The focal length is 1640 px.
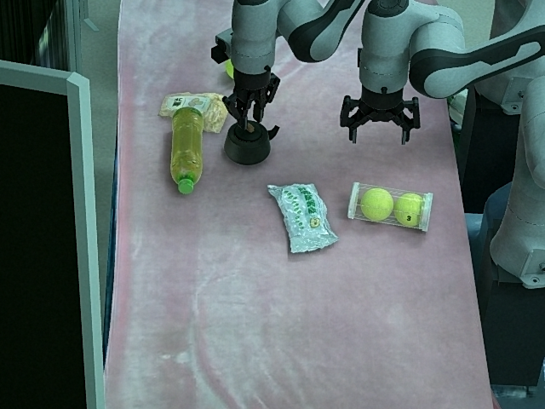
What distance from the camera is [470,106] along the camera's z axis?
3671mm

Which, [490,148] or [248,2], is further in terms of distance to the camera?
[490,148]

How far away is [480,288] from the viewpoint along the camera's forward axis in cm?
338.9

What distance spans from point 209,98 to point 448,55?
0.858 m

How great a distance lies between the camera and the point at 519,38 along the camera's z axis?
2.752 m

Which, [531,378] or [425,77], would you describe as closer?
[425,77]

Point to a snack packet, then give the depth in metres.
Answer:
(302, 228), 3.267 metres

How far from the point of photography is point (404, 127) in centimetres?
302.3

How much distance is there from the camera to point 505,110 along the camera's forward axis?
355.3cm

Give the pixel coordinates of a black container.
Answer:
[261, 146]

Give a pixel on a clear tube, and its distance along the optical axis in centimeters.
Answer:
[385,210], 326.8 centimeters

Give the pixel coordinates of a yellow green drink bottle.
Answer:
[191,139]

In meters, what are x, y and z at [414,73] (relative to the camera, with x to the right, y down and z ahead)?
(0.242, -0.223, 2.794)

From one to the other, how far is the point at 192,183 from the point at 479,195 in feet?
2.561

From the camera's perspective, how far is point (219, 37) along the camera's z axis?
10.725 feet

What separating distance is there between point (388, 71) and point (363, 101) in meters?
0.120

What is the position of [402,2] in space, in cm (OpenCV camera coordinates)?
(22.3, -34.7, 281.4)

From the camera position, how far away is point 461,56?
2.769 metres

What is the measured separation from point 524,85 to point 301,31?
2.098ft

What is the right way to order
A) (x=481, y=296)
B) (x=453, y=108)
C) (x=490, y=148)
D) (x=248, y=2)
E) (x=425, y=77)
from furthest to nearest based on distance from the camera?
(x=453, y=108)
(x=490, y=148)
(x=481, y=296)
(x=248, y=2)
(x=425, y=77)

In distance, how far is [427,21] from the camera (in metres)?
2.832
